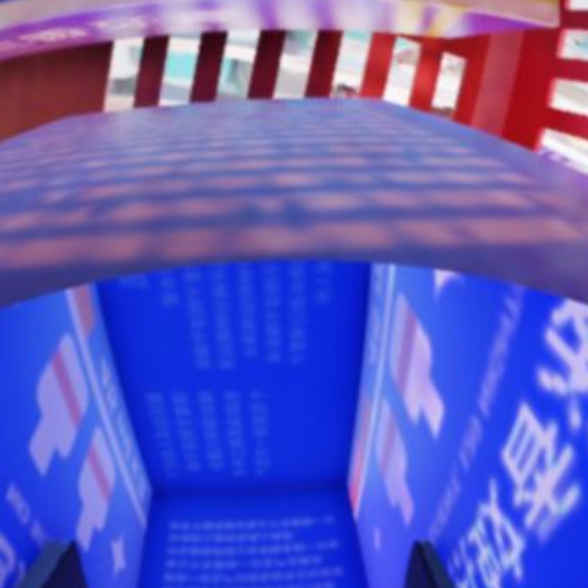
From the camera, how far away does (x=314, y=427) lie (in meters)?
0.138

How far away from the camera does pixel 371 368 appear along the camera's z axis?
0.383 feet

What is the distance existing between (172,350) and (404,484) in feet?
0.224

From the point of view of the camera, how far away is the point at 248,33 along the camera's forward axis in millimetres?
479

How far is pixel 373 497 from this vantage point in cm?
11.5

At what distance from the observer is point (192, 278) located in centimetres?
10.9

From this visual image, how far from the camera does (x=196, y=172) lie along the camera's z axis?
31mm

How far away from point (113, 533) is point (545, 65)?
16.9 cm

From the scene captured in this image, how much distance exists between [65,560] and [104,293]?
6.6 centimetres

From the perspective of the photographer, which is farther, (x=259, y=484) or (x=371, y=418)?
(x=259, y=484)

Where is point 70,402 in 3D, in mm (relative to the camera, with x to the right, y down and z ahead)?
(-47, 24, 87)

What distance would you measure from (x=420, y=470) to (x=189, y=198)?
0.073 metres

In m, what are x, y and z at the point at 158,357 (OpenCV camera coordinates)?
(-0.037, 0.018, 0.120)

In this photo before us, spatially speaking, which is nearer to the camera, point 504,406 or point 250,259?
point 250,259

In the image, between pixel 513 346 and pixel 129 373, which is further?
pixel 129 373

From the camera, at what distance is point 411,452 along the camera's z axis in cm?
8.6

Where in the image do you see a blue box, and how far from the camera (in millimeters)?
[251,294], 113 millimeters

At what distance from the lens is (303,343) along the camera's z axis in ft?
0.400
